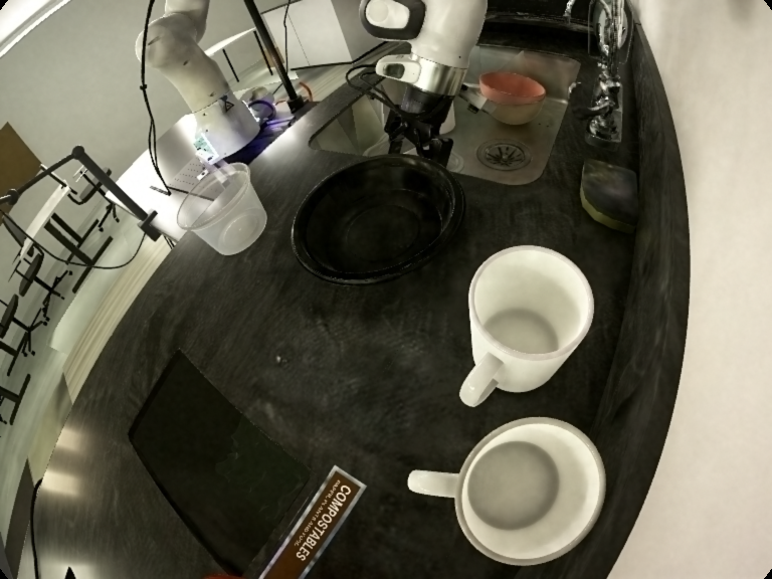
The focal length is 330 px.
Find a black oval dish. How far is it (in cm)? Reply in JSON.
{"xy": [398, 207], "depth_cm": 36.8}
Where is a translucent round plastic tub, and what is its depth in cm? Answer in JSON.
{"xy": [217, 202], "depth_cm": 42.2}
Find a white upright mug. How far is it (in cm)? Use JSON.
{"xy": [531, 490], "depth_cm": 19.0}
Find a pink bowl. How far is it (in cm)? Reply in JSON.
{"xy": [521, 84], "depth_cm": 62.9}
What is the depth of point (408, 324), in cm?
29.3
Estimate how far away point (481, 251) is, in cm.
31.4
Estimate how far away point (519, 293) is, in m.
0.242
